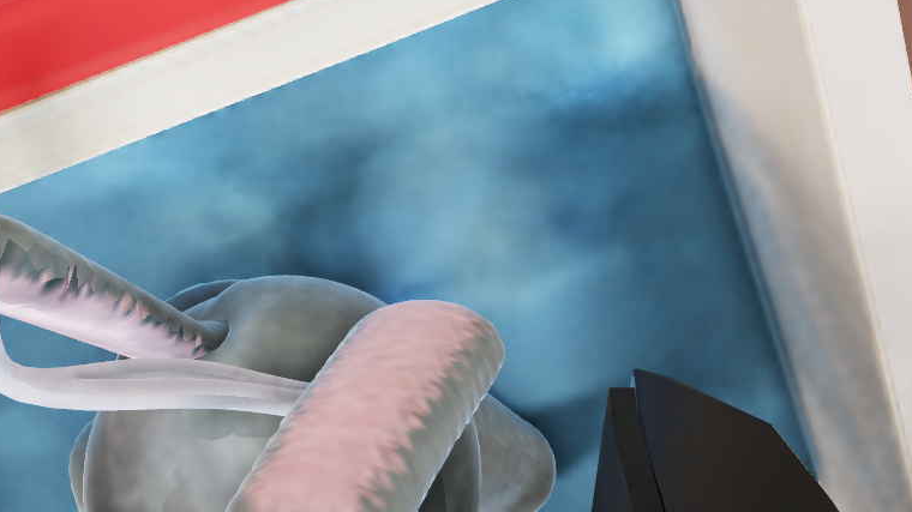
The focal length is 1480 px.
1. What's the along-axis gap between the gripper tips and the surface at (817, 337)?
11 millimetres
2. Determine how far the end effector tips are from the surface at (850, 451).
57 millimetres
3. If the gripper moves 60 millimetres in the direction it points, is it still short of the surface at (245, 140), or not? True or false?
false
4. The surface at (817, 337) left of the gripper? True or false?
false
5. what's the in-plane offset to the surface at (245, 140) from the tool tip's line
3 millimetres to the left, 9 millimetres up
